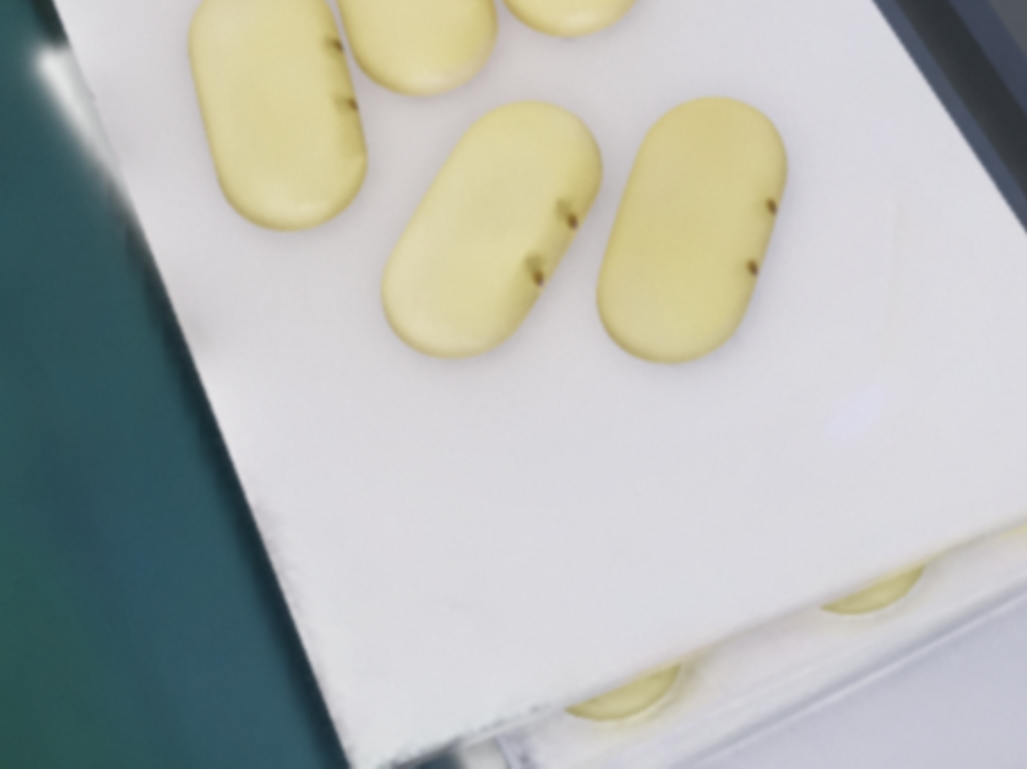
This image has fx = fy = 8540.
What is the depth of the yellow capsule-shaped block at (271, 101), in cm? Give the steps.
Actual size ≈ 4.2 cm
Endpoints: (201, 119), (350, 82)
Size in pixels = sqrt((350 - 201)^2 + (119 - 82)^2) = 154 px
Depth = focal length * actual size / size in pixels = 8540 * 4.2 / 154 = 232.9 cm
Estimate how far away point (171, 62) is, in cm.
237.7
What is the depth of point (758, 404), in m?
2.315
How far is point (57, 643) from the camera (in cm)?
232.3
